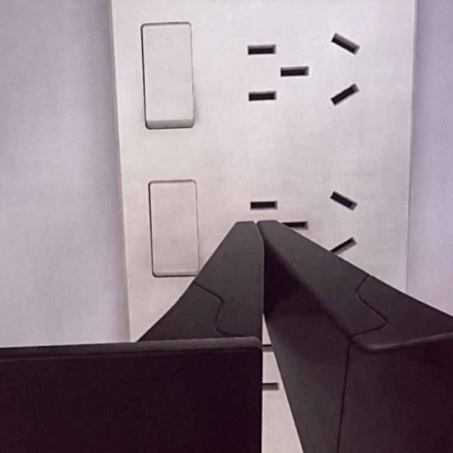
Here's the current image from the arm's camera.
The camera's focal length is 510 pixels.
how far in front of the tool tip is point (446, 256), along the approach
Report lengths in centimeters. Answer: Roughly 6 cm.
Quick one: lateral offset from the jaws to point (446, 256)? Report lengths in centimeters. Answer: Right: 8 cm.
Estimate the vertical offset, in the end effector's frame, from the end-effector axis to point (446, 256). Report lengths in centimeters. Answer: Down: 4 cm.
